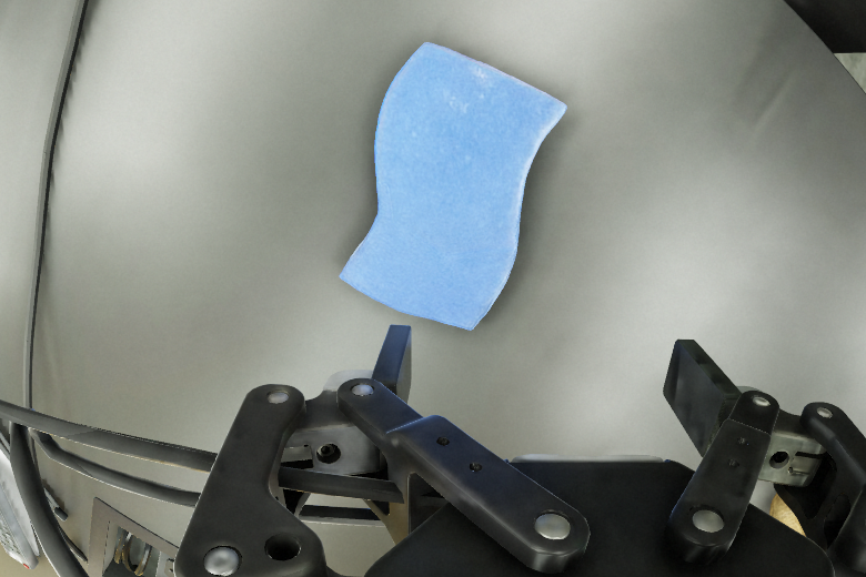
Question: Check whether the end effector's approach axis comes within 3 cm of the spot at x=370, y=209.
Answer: no

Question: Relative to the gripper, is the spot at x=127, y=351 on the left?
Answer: yes

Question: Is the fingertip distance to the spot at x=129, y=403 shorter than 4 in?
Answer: no

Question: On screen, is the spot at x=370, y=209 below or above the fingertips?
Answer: The spot at x=370, y=209 appears above the fingertips in the picture.

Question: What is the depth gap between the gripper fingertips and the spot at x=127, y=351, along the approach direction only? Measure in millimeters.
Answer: 75 mm from the fingertips.

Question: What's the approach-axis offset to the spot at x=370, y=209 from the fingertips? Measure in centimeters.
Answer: About 7.3 cm.

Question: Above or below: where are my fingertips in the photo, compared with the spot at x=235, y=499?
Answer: In the photo, the fingertips are above the spot at x=235, y=499.

